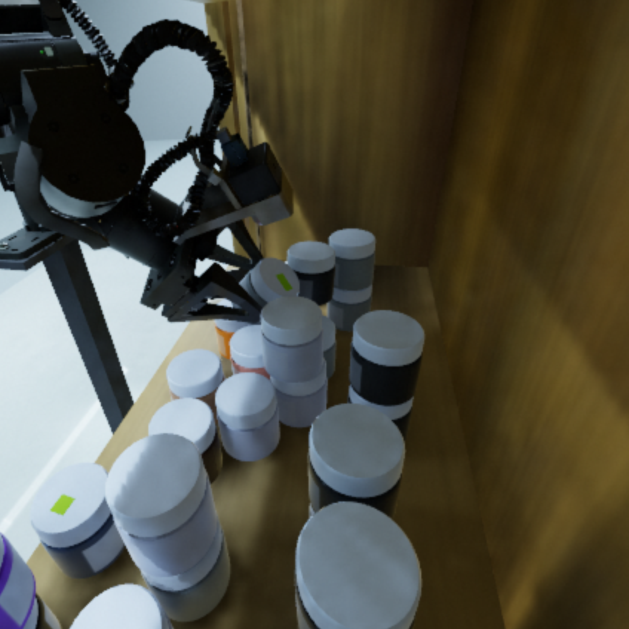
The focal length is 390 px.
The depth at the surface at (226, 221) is 26.9 cm.
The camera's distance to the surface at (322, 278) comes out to 37.3 cm.
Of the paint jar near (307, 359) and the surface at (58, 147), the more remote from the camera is the paint jar near (307, 359).
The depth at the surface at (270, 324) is 28.0 cm.
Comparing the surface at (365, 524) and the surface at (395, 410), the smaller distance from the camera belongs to the surface at (365, 524).
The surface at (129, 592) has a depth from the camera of 18.8 cm.
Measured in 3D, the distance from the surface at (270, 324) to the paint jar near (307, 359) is 3.9 cm.
